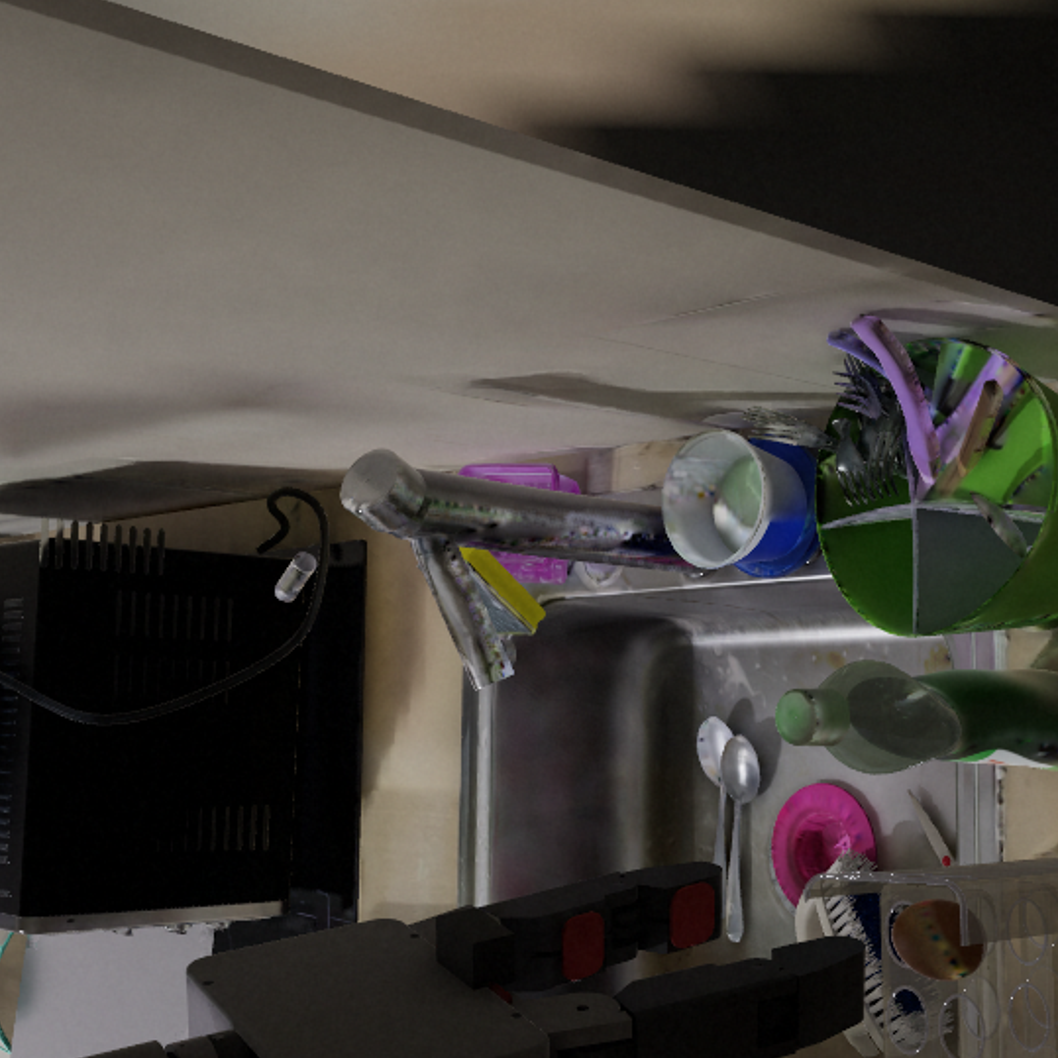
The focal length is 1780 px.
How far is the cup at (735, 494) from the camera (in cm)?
130.4
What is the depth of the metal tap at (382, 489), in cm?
119.4
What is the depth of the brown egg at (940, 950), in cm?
91.1
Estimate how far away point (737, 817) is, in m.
1.504
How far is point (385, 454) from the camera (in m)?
1.139
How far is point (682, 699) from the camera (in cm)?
156.8
